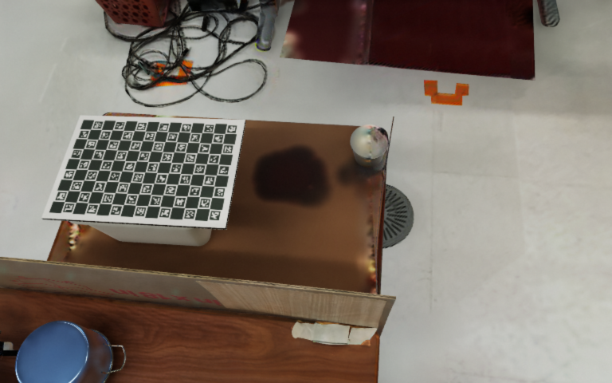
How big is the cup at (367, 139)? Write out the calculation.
True size: about 8.0 cm
Endpoints: (363, 125), (377, 165)
Size in the image = sqrt((377 - 363)^2 + (165 - 125)^2) = 42 px
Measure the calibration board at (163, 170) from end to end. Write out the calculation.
True size: about 30.1 cm
Endpoints: (61, 165), (236, 175)
Size in the image = sqrt((236 - 61)^2 + (175 - 165)^2) = 175 px
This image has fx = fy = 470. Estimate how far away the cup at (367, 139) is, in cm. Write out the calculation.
Distance from the camera = focal length * true size / size in the image = 470 * 8.0 / 42 = 89.5 cm
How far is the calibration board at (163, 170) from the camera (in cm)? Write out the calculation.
Distance from the camera = focal length * true size / size in the image = 470 * 30.1 / 175 = 80.8 cm
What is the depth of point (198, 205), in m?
0.734
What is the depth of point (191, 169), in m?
0.765
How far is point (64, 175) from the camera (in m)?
0.780
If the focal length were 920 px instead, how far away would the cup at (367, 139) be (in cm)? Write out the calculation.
Distance from the camera = focal length * true size / size in the image = 920 * 8.0 / 42 = 175.2 cm
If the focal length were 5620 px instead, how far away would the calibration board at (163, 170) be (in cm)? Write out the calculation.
Distance from the camera = focal length * true size / size in the image = 5620 * 30.1 / 175 = 966.6 cm
